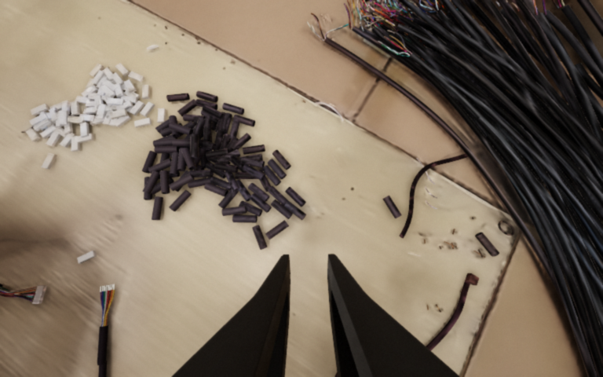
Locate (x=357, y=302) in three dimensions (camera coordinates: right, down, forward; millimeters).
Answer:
(16, 32, 66)

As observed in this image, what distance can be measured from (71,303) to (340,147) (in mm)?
266

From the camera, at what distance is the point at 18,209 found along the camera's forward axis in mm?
215

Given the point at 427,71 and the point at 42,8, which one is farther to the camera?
the point at 42,8

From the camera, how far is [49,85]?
0.248 meters

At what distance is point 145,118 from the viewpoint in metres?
0.239

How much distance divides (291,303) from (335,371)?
5.9 centimetres

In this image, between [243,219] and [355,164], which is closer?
[243,219]

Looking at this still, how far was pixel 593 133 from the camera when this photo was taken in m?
0.190

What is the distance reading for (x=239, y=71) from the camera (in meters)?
0.253

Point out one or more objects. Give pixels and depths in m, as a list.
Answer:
- thin dark cord (460, 305): 0.192 m
- dark sleeve (484, 239): 0.202 m

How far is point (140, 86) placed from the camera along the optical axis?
24.8 cm

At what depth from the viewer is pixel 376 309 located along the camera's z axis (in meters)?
0.063

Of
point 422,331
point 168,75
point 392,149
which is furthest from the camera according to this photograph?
point 168,75

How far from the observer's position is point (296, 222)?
212 mm

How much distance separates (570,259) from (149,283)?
333 mm

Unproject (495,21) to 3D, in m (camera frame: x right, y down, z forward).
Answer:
(0.204, -0.175, 0.249)

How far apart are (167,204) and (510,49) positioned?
0.346 meters
